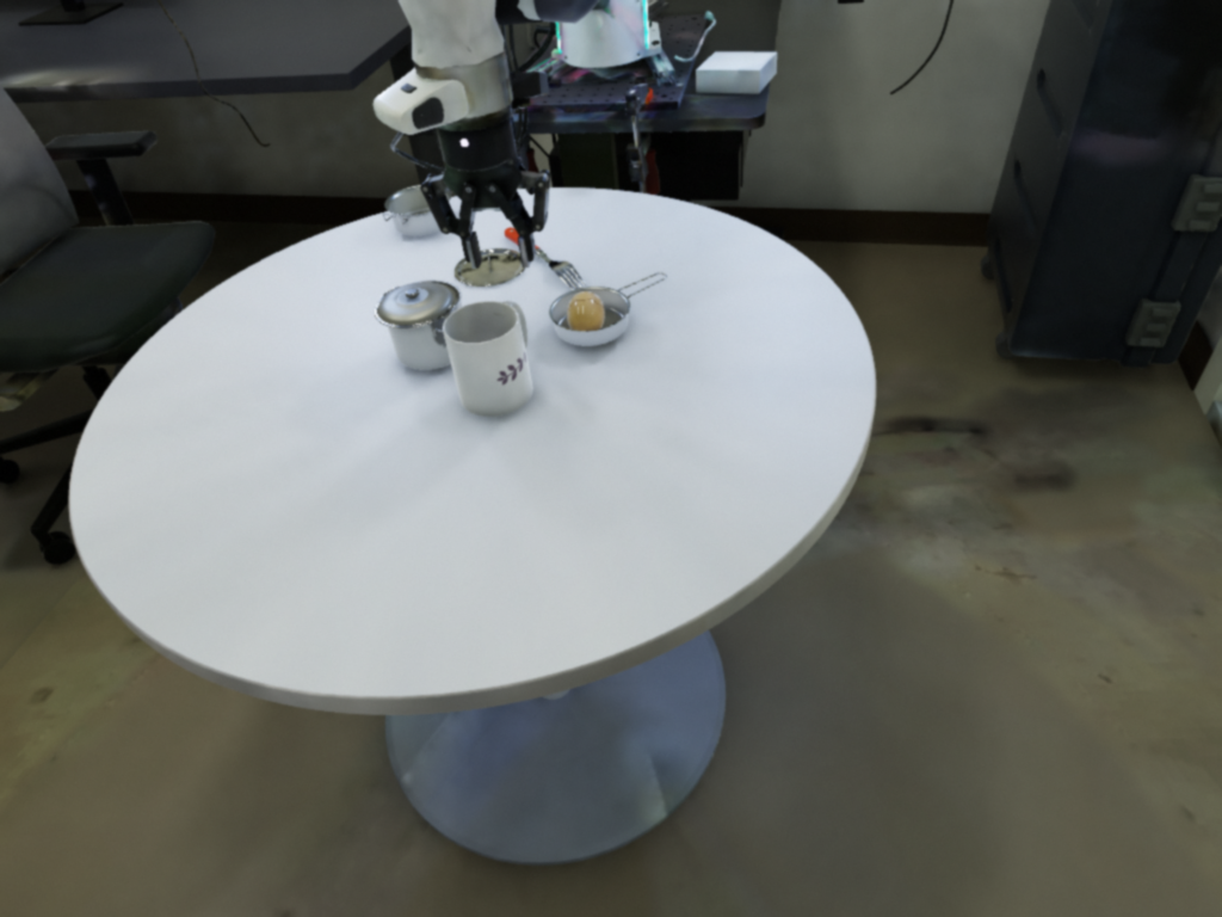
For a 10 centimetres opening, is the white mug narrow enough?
yep
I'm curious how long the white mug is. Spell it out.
twelve centimetres
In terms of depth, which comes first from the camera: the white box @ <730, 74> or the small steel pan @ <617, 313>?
the small steel pan
